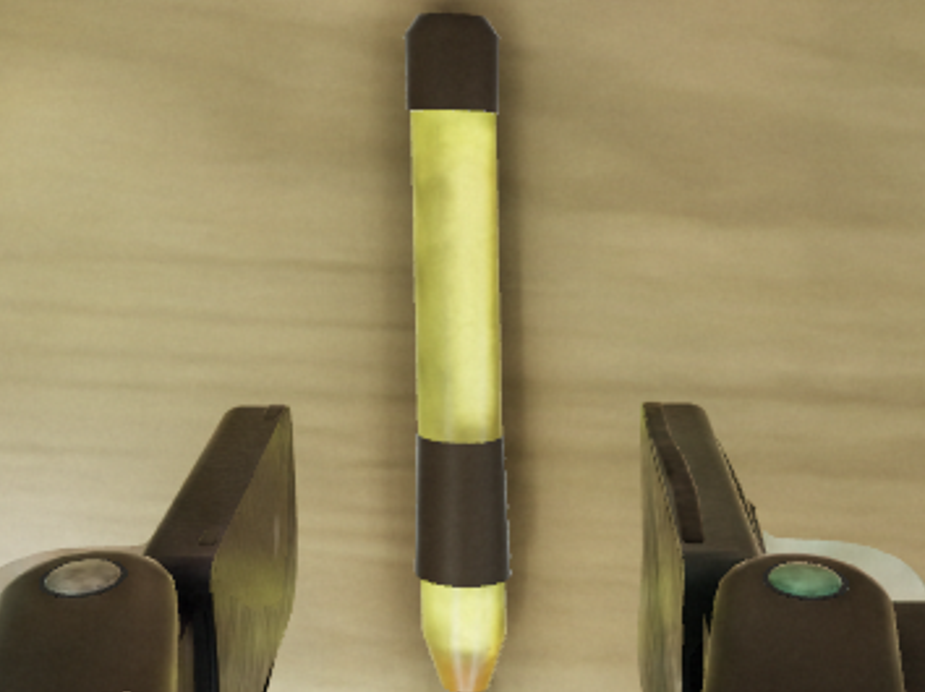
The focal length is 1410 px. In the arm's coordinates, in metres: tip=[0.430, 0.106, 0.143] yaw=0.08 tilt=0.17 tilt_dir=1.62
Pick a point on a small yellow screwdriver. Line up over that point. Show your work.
Small yellow screwdriver: pixel (455, 53)
Where the gripper would land: (478, 404)
Error right in the image: about -0.003 m
Error up in the image: about 0.048 m
Image right, in the arm's axes = (cos(yaw), sin(yaw)) = (cos(0.08), sin(0.08)) = (0.997, 0.080)
Image up, in the arm's axes = (-sin(yaw), cos(yaw)) = (-0.080, 0.997)
Move = error right * image right + error up * image up = -0.003 * (0.997, 0.080) + 0.048 * (-0.080, 0.997) = (-0.007, 0.048) m
New position = tip + move = (0.430, 0.106) + (-0.007, 0.048) = (0.423, 0.154) m
Distance to move = sqrt((-0.007)^2 + 0.048^2) = 0.049 m
Lined up already (within 0.02 m)? 0.049 >= 0.02, so no
